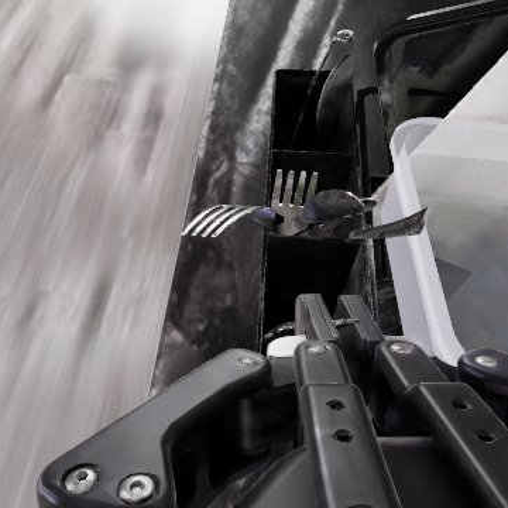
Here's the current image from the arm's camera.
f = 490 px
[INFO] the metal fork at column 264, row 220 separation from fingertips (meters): 0.120
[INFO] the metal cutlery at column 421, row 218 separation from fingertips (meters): 0.069
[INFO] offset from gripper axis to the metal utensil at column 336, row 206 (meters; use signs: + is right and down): [0.010, -0.031]
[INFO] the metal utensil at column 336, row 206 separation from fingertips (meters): 0.054
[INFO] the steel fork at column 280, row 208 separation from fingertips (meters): 0.117
